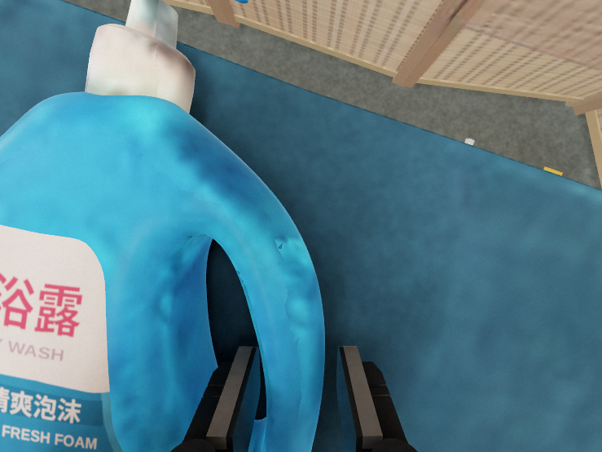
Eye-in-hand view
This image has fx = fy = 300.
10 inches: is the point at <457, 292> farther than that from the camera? no
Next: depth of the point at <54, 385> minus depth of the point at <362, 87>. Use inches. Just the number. -29.2
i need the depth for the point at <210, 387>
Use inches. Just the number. 3.7
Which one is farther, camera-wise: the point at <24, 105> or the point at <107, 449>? point at <24, 105>
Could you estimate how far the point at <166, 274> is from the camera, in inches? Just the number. 3.6
